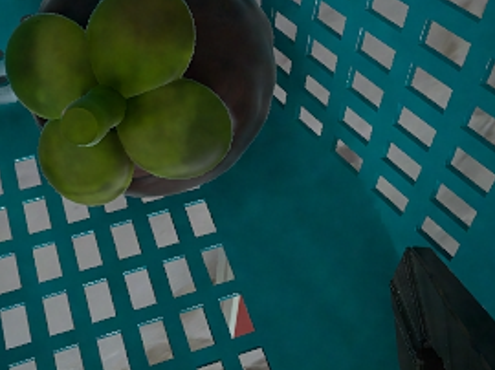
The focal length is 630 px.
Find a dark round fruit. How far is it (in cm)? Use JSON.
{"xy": [143, 48], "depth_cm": 11.5}
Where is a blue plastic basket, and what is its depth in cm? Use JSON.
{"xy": [285, 187], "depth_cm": 17.1}
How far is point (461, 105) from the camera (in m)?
0.115
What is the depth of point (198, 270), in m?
0.163
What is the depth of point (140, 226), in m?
0.170
